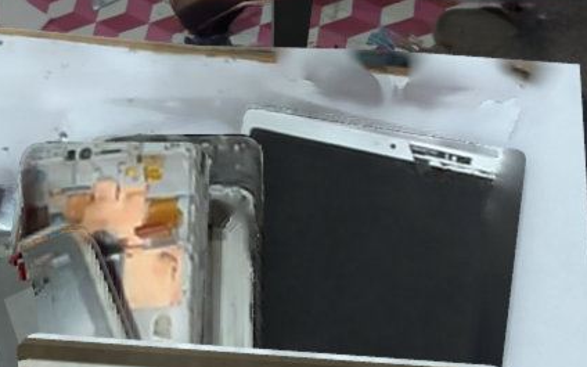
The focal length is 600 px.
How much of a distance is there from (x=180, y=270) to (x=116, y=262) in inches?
0.99

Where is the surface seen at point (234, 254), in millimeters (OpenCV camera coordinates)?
(-24, 28, 243)

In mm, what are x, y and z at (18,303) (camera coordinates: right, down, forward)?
(-101, 44, 219)

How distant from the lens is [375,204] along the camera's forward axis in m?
0.271

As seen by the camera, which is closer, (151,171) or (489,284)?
(151,171)

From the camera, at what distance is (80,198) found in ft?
0.782

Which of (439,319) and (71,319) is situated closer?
(71,319)

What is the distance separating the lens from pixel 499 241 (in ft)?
0.883

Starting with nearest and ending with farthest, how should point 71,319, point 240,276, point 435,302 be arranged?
1. point 71,319
2. point 240,276
3. point 435,302

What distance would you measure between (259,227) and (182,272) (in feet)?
0.116

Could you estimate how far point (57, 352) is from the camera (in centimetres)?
8.4

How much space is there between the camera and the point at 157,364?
3.36 inches

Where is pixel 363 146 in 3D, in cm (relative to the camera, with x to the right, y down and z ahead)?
(3.2, -1.7, 27.7)

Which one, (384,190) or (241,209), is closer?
(241,209)

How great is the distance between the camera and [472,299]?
26.3cm

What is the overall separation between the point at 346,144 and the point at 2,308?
0.157 m

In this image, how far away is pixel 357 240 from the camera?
0.876 feet

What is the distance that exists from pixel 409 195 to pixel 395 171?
0.013 m

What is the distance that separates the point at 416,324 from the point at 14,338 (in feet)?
0.519

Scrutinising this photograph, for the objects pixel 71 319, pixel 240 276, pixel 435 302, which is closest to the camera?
pixel 71 319

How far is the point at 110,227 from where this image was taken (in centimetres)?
23.6

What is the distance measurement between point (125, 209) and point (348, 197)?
97 millimetres

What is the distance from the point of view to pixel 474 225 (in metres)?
0.270
